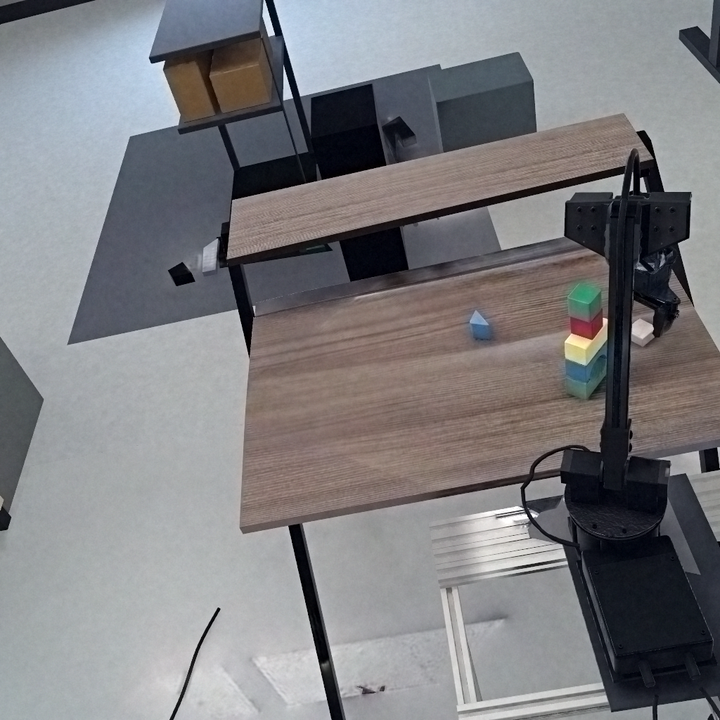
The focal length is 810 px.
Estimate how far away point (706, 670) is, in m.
0.77
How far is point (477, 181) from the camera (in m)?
1.21
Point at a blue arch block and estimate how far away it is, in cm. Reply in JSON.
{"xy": [570, 371], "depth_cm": 102.5}
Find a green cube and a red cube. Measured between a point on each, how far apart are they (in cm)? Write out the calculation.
Green cube: pixel (579, 299), depth ≈ 95.5 cm
Red cube: pixel (594, 325), depth ≈ 97.5 cm
Gap across the image ≈ 3.8 cm
Depth gap = 97.5 − 95.5 = 2.0 cm
Total distance = √(gap across the image² + depth gap²) = √(3.8² + 2.0²) = 4.3 cm
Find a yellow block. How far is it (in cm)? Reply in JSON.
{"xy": [579, 354], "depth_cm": 99.3}
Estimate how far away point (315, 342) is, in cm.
123.1
